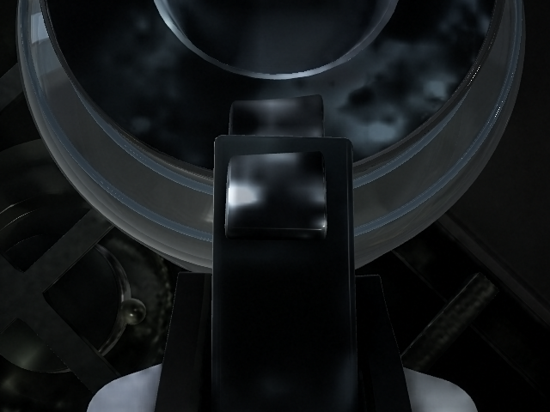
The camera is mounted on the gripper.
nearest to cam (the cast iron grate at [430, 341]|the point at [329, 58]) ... the point at [329, 58]
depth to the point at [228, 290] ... 117 millimetres
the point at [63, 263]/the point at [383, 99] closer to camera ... the point at [383, 99]
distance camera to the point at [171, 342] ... 119 millimetres
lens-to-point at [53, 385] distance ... 281 millimetres
